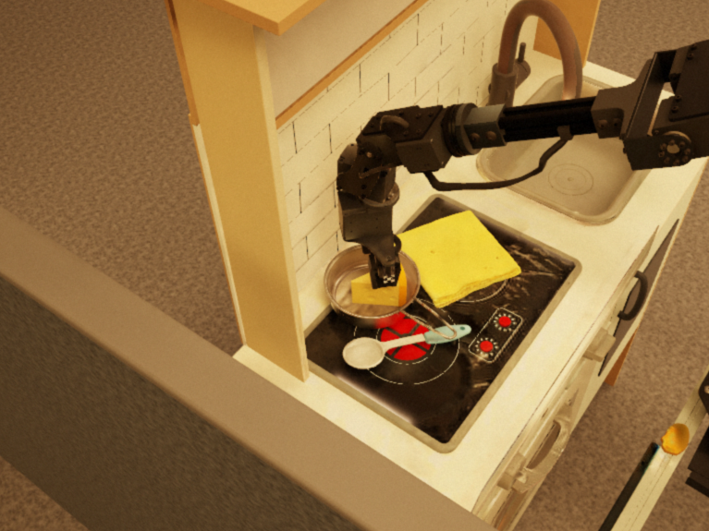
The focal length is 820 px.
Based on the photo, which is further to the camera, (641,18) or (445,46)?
(641,18)

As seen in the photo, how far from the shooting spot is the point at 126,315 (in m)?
0.571

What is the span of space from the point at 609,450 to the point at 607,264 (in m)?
0.667

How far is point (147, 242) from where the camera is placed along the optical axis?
1.784 m

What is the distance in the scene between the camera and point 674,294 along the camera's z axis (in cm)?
165.9

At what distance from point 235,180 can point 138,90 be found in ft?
5.278

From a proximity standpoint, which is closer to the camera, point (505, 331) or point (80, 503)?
point (505, 331)

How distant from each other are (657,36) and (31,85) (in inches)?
65.71

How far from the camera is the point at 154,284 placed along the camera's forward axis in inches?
67.27

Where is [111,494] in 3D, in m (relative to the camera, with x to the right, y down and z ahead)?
(-0.288, 0.272, 0.975)

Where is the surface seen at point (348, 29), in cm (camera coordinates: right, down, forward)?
(-0.5, -18.3, 63.3)

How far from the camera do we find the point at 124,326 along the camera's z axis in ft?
1.855

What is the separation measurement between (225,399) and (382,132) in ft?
0.865

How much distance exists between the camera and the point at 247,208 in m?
0.645

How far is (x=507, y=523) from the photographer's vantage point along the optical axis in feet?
3.508

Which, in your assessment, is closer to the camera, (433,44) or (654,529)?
(433,44)

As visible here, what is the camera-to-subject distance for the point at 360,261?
88.8 cm
